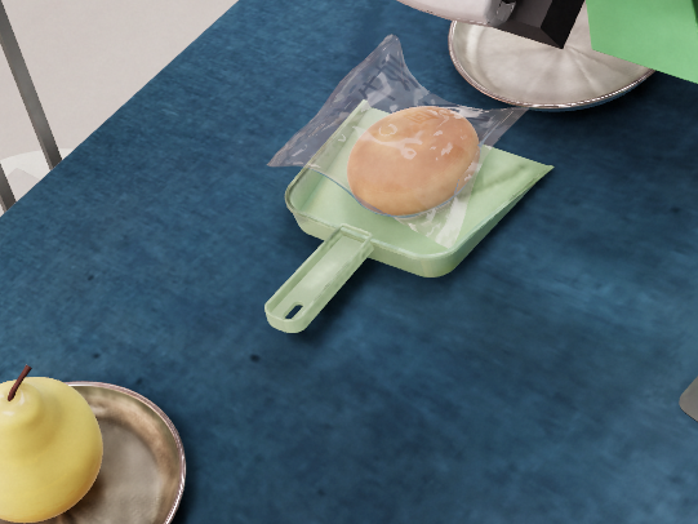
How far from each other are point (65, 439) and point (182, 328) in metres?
0.129

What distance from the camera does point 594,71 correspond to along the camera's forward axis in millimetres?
1083

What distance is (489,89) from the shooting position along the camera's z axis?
3.557 feet

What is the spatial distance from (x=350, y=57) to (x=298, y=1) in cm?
6.9

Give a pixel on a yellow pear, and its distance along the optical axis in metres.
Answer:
(47, 449), 0.884 metres

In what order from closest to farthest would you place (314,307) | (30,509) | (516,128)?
(30,509) → (314,307) → (516,128)

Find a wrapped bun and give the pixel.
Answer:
(423, 155)

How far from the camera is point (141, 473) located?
935mm

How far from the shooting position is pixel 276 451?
0.933 m

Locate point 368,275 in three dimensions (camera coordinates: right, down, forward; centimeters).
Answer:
(1.1, 0.8, 100.4)

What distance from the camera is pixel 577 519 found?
877 millimetres

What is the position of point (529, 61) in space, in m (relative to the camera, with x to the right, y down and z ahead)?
(0.110, -0.122, 1.098)

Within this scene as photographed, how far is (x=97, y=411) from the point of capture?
965 millimetres

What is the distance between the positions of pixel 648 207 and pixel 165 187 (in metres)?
0.285

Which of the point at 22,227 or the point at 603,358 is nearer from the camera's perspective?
the point at 603,358

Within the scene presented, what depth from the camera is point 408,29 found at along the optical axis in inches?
44.83

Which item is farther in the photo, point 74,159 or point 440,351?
point 74,159

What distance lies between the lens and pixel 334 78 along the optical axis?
1.118 m

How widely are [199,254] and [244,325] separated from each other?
6.4 centimetres
